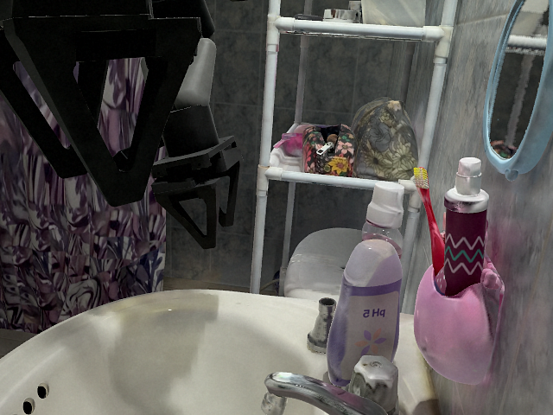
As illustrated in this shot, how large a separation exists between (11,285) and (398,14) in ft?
5.489

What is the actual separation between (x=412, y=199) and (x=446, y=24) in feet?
0.811

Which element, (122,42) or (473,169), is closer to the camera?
(122,42)

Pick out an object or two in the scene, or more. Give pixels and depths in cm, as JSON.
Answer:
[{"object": "floral zip pouch", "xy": [344, 153], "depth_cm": 78.9}, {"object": "white rack", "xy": [276, 165], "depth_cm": 86.0}, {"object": "pink wall toothbrush holder", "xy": [467, 354], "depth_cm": 36.7}, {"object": "purple soap bottle", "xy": [374, 316], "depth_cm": 51.7}]

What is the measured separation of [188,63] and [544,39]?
234 mm

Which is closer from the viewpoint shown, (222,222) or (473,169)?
(473,169)

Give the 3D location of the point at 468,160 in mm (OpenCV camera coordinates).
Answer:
(137, -34, 363)

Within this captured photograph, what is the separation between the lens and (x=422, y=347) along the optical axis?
1.336 ft

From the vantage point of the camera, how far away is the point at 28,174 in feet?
5.454

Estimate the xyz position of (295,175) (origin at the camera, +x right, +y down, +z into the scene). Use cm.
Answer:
(3.0, -4.9, 78.5)

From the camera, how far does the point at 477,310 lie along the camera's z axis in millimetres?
362

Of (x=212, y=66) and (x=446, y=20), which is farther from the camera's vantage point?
(x=446, y=20)

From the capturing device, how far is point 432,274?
0.422 meters

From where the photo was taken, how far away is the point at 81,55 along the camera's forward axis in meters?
0.180

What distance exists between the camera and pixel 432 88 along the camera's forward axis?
715 millimetres

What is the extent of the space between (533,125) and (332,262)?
78.3 centimetres

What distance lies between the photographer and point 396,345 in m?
0.551

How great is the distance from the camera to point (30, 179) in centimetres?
166.3
